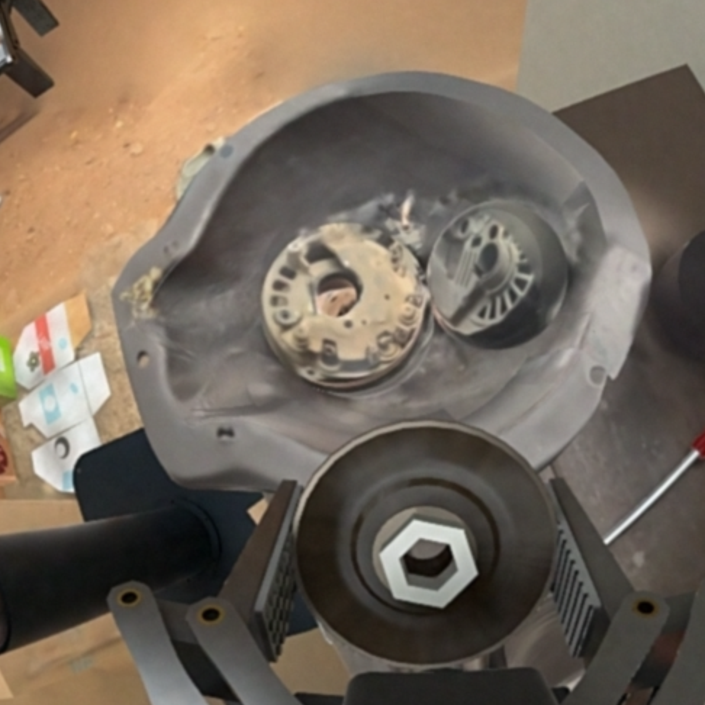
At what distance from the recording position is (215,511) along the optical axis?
1.005 m

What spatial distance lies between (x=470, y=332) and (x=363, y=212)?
15.1 cm

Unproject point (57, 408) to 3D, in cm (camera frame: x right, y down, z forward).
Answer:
(-93.4, 20.2, 141.1)

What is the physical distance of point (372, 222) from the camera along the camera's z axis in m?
0.421

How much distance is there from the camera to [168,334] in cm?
35.8

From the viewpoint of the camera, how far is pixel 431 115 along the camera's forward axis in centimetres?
33.2

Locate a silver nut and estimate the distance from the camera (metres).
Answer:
(399, 588), 0.118 metres

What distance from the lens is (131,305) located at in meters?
0.332

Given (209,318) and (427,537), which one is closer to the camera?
(427,537)

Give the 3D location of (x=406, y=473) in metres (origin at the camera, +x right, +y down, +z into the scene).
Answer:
(0.015, 0.034, 0.138)

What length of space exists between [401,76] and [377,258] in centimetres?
13.6

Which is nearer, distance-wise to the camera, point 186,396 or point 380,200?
point 186,396

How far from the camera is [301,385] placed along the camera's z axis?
16.18 inches

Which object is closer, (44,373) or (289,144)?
(289,144)

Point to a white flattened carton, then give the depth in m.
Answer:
[39,348], 1.456 m

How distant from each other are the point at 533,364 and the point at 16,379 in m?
1.694

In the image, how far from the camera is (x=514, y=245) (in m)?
0.327

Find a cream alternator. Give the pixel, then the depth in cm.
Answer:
[359, 335], 32.3 cm

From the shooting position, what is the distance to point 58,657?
900mm

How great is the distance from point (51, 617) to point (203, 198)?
57.3cm
